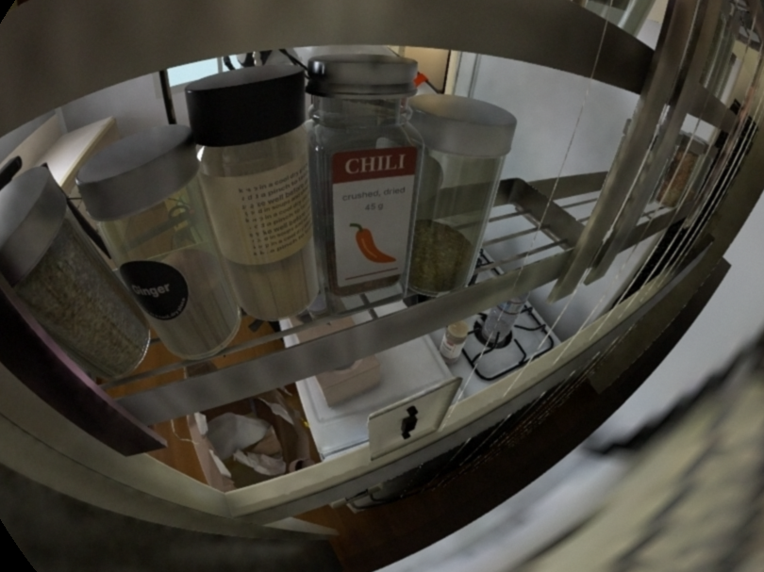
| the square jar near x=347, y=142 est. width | 0.041 meters |
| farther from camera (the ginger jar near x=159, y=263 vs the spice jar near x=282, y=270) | the spice jar |
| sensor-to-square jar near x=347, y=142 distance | 0.100 meters |
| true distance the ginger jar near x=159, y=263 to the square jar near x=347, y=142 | 0.073 meters |
